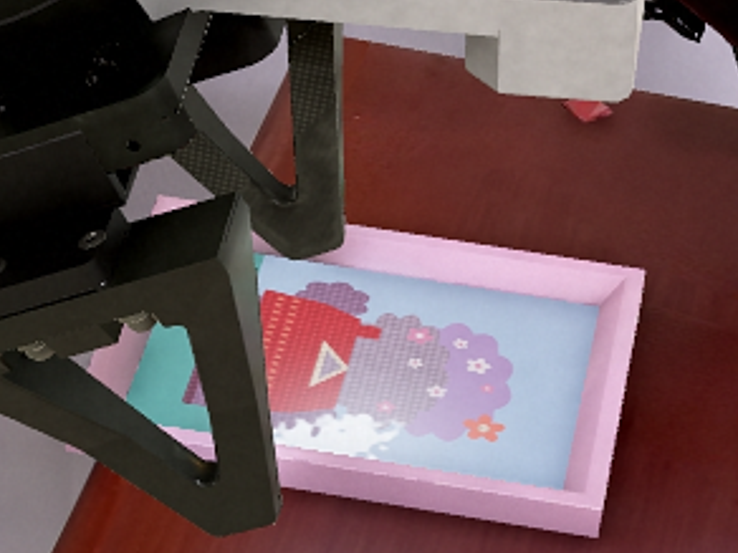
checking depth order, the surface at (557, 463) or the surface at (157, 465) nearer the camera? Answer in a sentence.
Of the surface at (557, 463) and the surface at (157, 465), the lower depth value goes to the surface at (157, 465).

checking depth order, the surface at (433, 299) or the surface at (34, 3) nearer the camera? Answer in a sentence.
Of the surface at (433, 299) and the surface at (34, 3), the lower depth value goes to the surface at (34, 3).

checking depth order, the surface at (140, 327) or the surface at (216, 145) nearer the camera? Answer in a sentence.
Of the surface at (140, 327) and the surface at (216, 145), the lower depth value goes to the surface at (140, 327).

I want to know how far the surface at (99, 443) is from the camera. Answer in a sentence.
Along the camera's viewing axis, the surface at (99, 443) is 58.6 centimeters out.

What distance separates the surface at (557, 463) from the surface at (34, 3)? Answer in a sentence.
distance from the surface at (557, 463) to the surface at (34, 3) is roughly 53.0 centimeters

